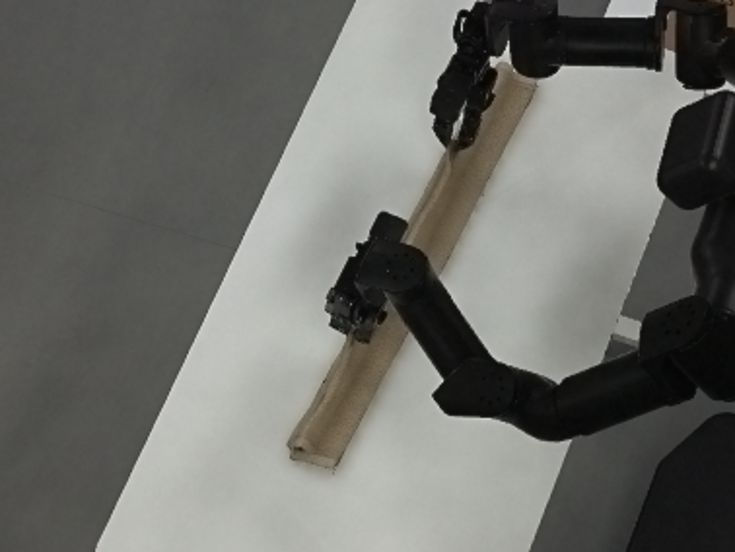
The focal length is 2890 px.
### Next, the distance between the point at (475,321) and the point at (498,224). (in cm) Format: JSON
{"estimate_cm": 19}

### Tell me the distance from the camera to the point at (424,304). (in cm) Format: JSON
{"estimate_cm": 406}

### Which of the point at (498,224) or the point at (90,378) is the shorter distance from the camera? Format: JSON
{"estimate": "point at (498,224)"}

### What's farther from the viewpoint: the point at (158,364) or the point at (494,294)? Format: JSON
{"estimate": "point at (158,364)"}

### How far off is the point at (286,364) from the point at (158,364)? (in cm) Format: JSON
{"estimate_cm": 100}

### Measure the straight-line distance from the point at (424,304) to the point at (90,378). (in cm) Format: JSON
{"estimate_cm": 147}

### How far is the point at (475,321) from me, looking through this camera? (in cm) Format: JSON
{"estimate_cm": 447}

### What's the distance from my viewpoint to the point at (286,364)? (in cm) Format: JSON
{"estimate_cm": 444}

